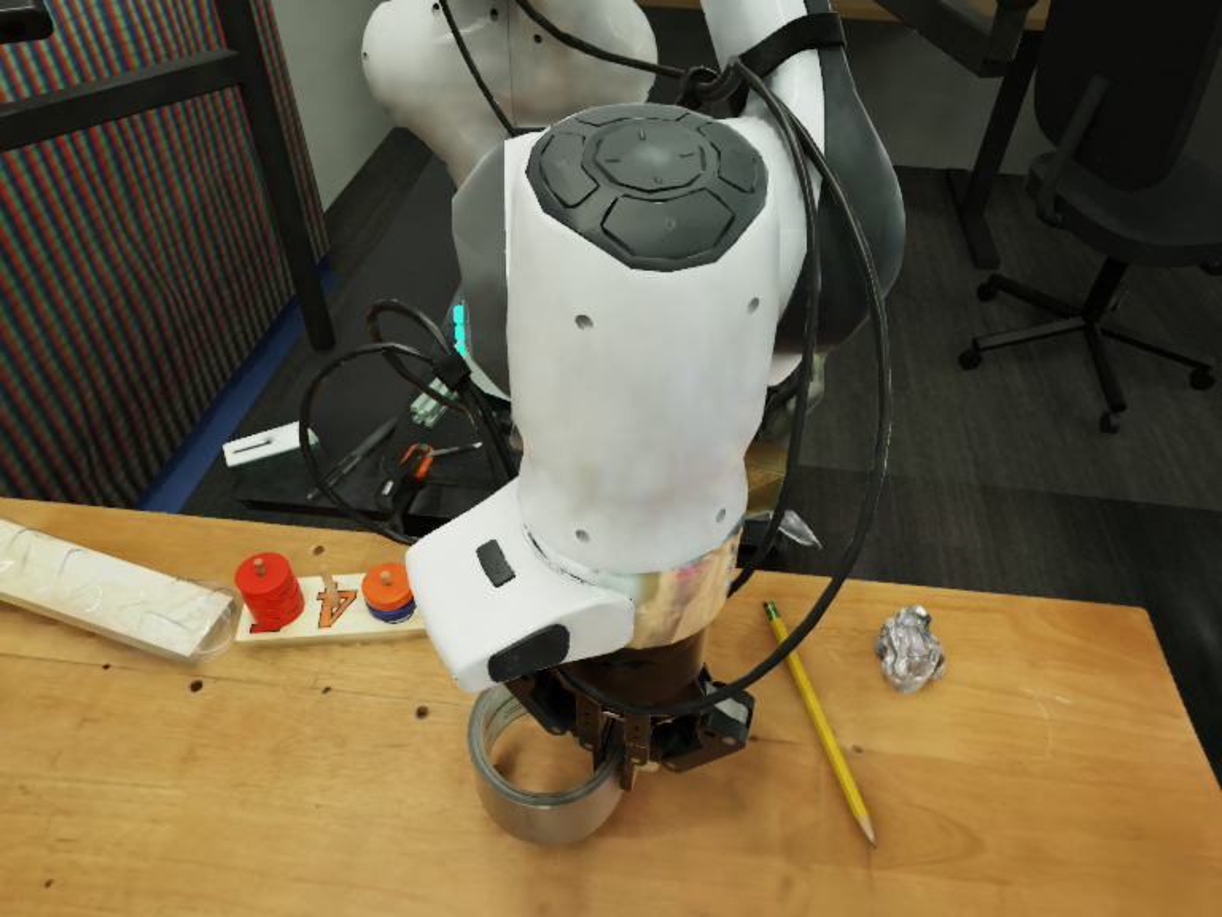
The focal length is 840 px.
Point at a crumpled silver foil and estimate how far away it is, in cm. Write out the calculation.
Pixel: (910, 645)
Opposite edges: (894, 614), (923, 684)
Apparent size = sqrt((923 - 894)^2 + (684 - 614)^2) = 76 px
Physical size ≈ 5.3 cm
Distance = focal length * physical size / apparent size = 840 * 5.3 / 76 = 58.6 cm
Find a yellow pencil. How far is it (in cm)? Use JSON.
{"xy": [844, 774], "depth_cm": 52.7}
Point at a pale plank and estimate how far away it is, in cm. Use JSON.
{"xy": [196, 631], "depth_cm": 58.4}
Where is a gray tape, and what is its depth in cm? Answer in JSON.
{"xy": [509, 807], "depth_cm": 44.3}
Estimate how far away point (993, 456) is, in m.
2.003
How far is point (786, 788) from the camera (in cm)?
52.7
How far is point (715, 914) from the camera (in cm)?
47.4
